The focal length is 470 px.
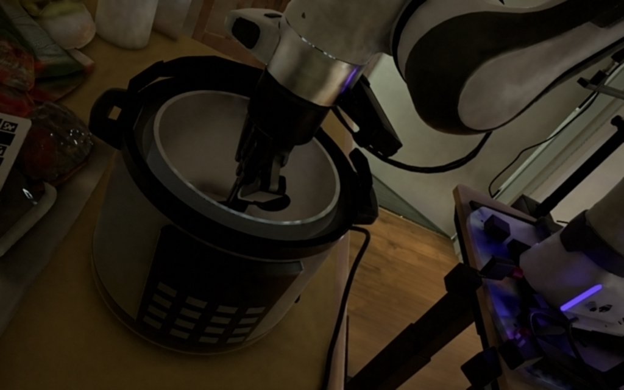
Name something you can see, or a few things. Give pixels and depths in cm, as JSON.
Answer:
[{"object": "dark cable", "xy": [356, 262], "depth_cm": 64.8}, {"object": "pressure cooker", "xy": [203, 264], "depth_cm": 41.4}]

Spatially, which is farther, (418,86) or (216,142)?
(216,142)

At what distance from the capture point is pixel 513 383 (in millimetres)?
683

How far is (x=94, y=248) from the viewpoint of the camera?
51.9 centimetres

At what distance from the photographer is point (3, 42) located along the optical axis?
2.285ft

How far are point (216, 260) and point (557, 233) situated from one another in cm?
67.2

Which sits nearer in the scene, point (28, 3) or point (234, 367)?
point (234, 367)

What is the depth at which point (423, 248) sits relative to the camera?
230.5 cm

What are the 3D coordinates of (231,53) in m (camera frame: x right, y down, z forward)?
(-0.294, -0.516, 1.694)

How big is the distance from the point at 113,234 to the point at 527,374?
2.007 feet

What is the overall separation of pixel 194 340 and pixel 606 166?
2.01 metres

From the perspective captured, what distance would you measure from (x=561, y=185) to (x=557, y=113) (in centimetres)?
106.8

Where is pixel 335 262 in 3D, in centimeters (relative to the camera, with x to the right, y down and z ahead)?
(3.9, 11.3, 77.2)

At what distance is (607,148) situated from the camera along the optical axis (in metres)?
1.01

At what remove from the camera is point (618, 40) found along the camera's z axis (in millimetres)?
346

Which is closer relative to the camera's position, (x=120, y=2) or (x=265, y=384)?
(x=265, y=384)

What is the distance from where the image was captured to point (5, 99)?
0.64m

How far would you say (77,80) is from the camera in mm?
789
